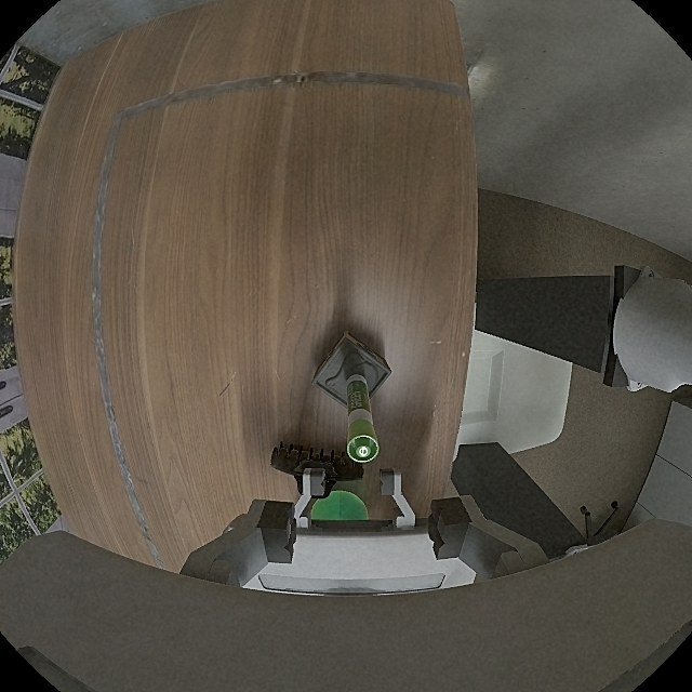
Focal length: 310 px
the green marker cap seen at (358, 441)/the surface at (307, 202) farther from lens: The surface at (307, 202).
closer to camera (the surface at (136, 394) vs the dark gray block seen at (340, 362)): The dark gray block seen at (340, 362).
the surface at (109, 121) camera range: 272 millimeters.
